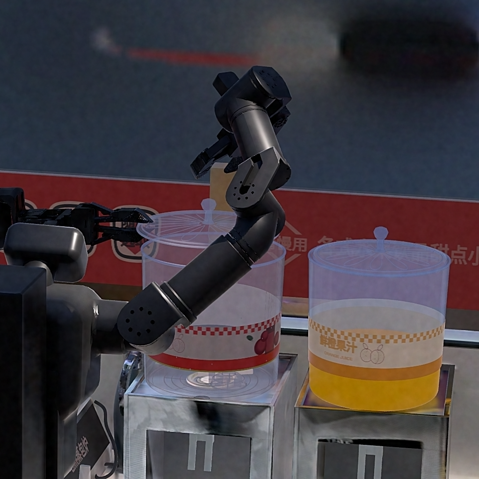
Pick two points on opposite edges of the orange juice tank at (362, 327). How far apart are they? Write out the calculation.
True size ~ 28.0 cm
Edge pixels: (308, 325), (444, 332)
Size in pixels = sqrt((444 - 308)**2 + (332 - 325)**2) = 136 px
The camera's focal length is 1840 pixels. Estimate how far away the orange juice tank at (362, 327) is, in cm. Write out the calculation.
Distance from the camera = focal length * true size / size in pixels = 1840 * 28.0 / 136 = 378.8 cm
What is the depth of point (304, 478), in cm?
378.1
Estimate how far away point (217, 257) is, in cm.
337.6
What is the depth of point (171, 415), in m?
3.80
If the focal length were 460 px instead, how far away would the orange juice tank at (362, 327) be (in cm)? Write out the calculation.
Distance from the camera = focal length * true size / size in pixels = 460 * 28.0 / 136 = 94.7 cm
